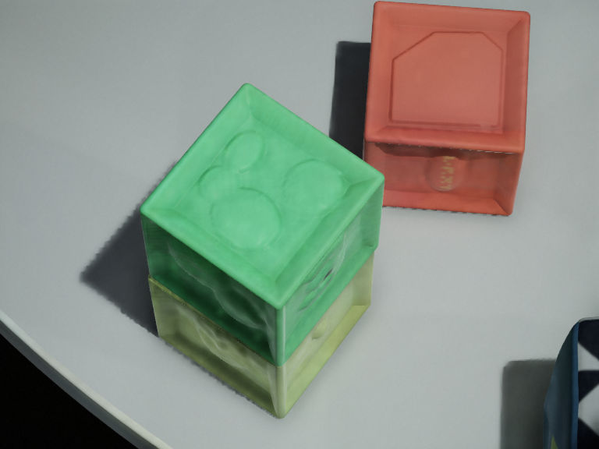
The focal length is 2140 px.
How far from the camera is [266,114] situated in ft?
2.15

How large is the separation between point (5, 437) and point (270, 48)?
0.77 metres

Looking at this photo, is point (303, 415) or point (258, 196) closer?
point (258, 196)

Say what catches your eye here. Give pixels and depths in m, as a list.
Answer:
- green cube (237, 216): 0.644 m
- red-orange cube (473, 114): 0.718 m

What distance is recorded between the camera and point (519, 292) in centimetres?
74.7

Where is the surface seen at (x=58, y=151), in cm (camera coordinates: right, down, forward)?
(-8.6, -2.6, 77.0)

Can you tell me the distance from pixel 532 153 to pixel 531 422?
0.10 meters

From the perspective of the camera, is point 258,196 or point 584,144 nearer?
point 258,196

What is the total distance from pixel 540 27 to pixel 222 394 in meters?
0.18

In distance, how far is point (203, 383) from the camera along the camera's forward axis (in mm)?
734

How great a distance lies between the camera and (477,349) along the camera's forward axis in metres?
0.74

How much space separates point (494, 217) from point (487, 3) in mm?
87

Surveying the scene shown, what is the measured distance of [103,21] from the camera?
2.596 feet

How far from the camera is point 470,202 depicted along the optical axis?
75.5cm

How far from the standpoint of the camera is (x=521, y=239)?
2.477 feet

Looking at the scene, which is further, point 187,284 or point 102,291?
point 102,291

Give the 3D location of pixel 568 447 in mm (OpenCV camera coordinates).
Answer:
(81, 67, 647)

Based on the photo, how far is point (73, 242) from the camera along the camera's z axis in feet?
2.48
